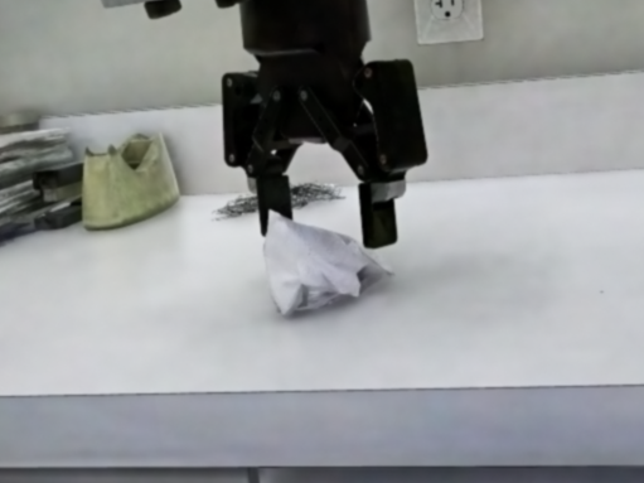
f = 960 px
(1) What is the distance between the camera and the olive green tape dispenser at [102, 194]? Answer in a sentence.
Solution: The depth at the olive green tape dispenser at [102, 194] is 930 millimetres.
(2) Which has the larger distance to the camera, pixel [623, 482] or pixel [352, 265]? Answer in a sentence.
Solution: Checking pixel [623, 482] against pixel [352, 265], the farther from the camera turns out to be pixel [352, 265].
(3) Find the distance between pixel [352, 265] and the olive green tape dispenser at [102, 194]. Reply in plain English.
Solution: Straight-line distance, pixel [352, 265] to the olive green tape dispenser at [102, 194]: 409 millimetres.
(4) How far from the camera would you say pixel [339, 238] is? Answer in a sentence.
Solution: The z-distance from the camera to pixel [339, 238] is 593 millimetres.
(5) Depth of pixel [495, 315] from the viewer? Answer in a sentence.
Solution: From the lens, pixel [495, 315] is about 526 millimetres away.
